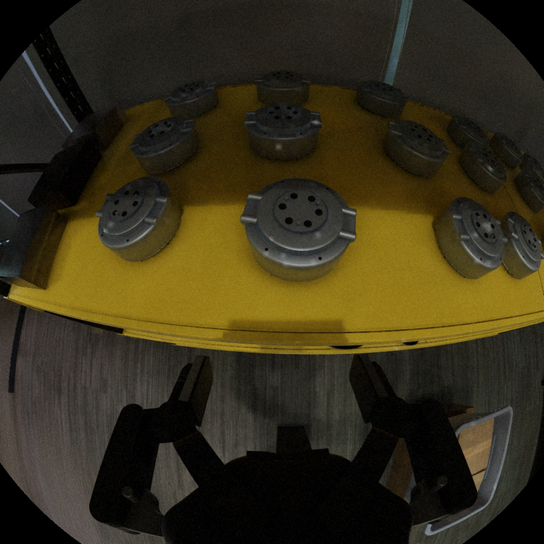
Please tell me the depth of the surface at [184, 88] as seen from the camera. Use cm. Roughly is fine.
I'd estimate 29 cm.
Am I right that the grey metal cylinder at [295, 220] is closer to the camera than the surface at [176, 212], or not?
Yes
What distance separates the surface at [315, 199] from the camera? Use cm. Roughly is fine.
That's 18 cm.
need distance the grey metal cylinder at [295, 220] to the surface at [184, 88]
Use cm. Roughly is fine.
It comes to 35 cm.
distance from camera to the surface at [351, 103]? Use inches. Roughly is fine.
About 13 in.
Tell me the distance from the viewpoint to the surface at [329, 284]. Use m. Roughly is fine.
The surface at [329, 284] sits about 0.20 m away.
